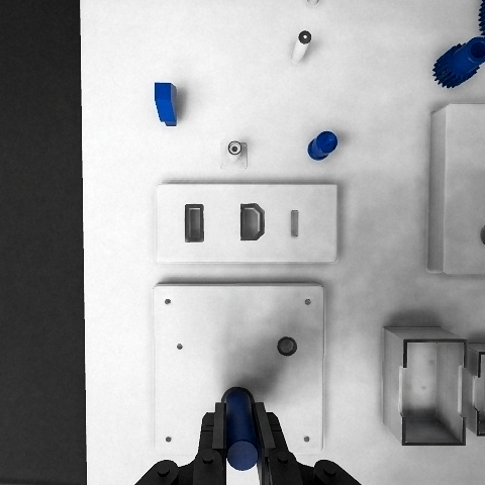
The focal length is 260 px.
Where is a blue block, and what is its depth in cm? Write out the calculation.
Position in the image: (164, 94)
Edge pixels: (165, 82), (165, 126)
Size in the image = 126 − 82 = 44 px
True size ≈ 2.7 cm
Depth = focal length × true size / size in the image = 260 × 2.7 / 44 = 16.0 cm
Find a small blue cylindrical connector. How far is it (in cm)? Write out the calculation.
Position in the image: (321, 150)
Edge pixels: (310, 156), (335, 134)
Size in the image = √((335 − 310)² + (156 − 134)²) = 33 px
True size ≈ 2.2 cm
Depth = focal length × true size / size in the image = 260 × 2.2 / 33 = 17.3 cm
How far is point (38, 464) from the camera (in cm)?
18.8
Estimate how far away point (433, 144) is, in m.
0.172
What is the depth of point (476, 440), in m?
0.182
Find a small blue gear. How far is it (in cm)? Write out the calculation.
Position in the image: (462, 69)
Edge pixels: (451, 47), (472, 75)
Size in the image = √((472 − 451)² + (75 − 47)²) = 35 px
True size ≈ 2.2 cm
Depth = focal length × true size / size in the image = 260 × 2.2 / 35 = 16.3 cm
